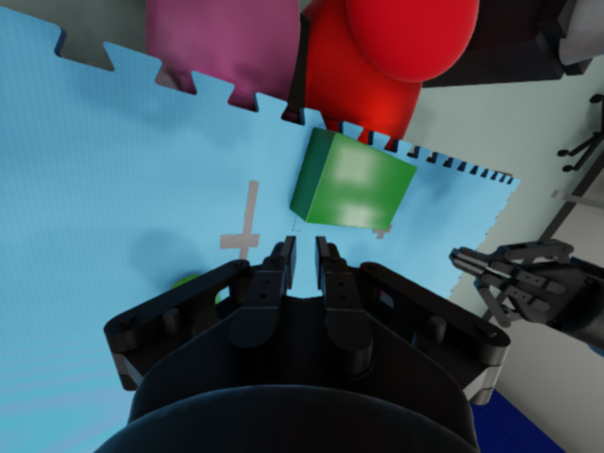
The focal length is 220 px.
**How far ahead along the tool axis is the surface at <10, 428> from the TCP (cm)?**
1 cm.

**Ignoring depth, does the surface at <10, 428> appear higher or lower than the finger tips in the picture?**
Lower.

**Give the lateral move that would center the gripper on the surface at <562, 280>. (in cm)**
Right: 29 cm.

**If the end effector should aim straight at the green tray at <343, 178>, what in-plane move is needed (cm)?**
Right: 4 cm, up: 4 cm.

